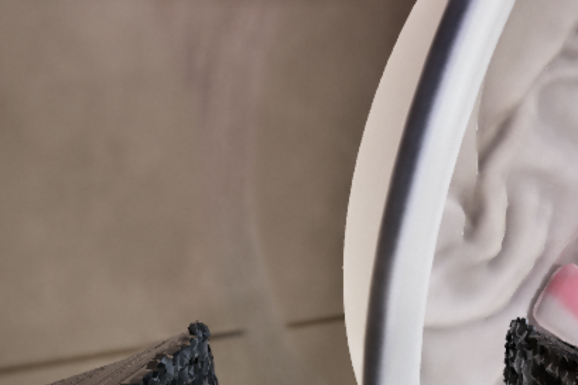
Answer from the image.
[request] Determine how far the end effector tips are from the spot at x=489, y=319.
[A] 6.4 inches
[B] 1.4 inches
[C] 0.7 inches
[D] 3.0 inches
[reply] [A] 6.4 inches
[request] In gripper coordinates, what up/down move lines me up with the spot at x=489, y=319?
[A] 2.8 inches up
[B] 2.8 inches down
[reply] [B] 2.8 inches down
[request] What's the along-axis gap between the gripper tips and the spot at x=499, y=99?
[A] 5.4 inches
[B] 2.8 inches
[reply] [A] 5.4 inches
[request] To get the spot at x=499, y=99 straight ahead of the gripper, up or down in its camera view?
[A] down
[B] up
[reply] [B] up
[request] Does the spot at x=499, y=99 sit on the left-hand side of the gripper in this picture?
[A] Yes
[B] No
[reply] [B] No
